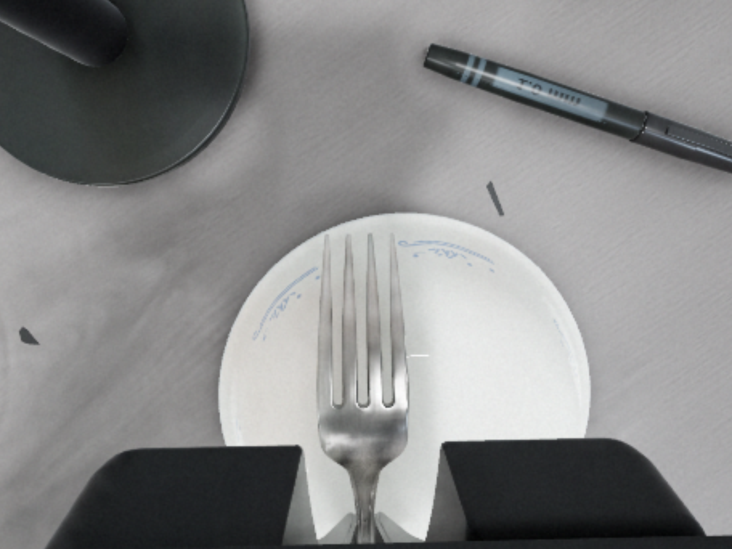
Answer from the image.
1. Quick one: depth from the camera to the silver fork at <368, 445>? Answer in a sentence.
Along the camera's viewing axis, the silver fork at <368, 445> is 12.8 cm out.
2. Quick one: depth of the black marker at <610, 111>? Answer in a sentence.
Along the camera's viewing axis, the black marker at <610, 111> is 17.9 cm out.
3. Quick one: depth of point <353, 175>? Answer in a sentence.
Along the camera's viewing axis, point <353, 175> is 19.2 cm out.
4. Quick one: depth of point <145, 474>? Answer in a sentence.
Along the camera's viewing axis, point <145, 474> is 4.5 cm out.
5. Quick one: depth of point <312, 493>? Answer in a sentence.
Along the camera's viewing axis, point <312, 493> is 16.0 cm out.
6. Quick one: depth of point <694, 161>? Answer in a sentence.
Along the camera's viewing axis, point <694, 161> is 18.7 cm out.
